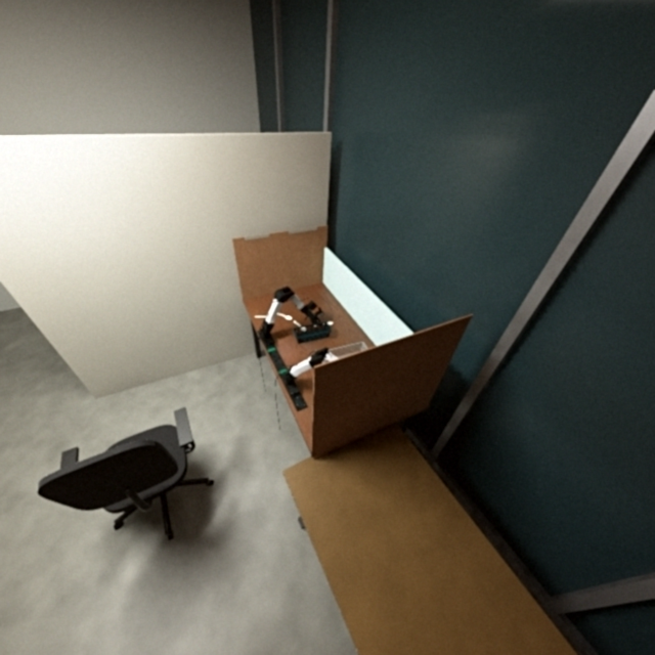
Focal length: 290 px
Input: What's the camera's distance to pixel (369, 144)? Report lengths in m. Answer in a sentence.
Output: Its depth is about 2.01 meters.
Input: Tell me the distance from the viewpoint to the dark plastic container at (315, 336). Report lengths in m. Answer in a sentence.
Output: The dark plastic container at (315, 336) sits about 2.31 meters away.
Input: how far is the dark plastic container at (315, 336) from pixel (369, 144) in real life
Report lengths in m. Answer in a sentence.
Output: It comes to 1.43 meters.
